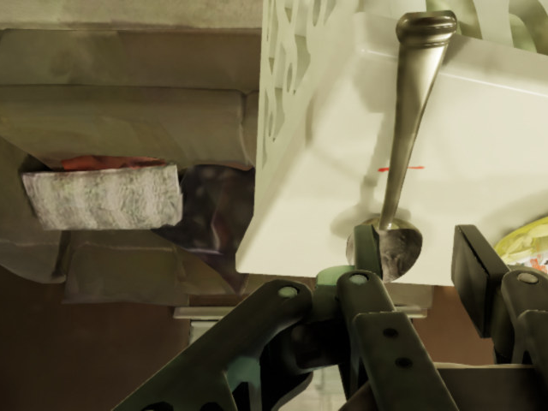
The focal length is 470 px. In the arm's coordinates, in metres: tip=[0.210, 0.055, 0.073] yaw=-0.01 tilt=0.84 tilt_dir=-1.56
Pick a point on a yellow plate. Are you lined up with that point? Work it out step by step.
Yellow plate: at (534, 238)
Where the gripper would land if lowered straight down: (404, 169)
Gap right in the image ≈ 0.079 m
Gap up in the image ≈ -0.073 m
Image right, in the arm's axes = (cos(yaw), sin(yaw)) = (cos(-0.01), sin(-0.01)) = (1.000, -0.010)
Image up, in the arm's axes = (-sin(yaw), cos(yaw)) = (0.010, 1.000)
Move = gap right × image right + gap up × image up = 0.079 × (1.000, -0.010) + (-0.073) × (0.010, 1.000) = (0.078, -0.074) m
Target = tip + move = (0.210, 0.055) + (0.078, -0.074) = (0.288, -0.019) m
Distance to move = √(0.078² + (-0.074)²) = 0.108 m
Lined up (within 0.02 m)? 0.108 ≥ 0.02, so no
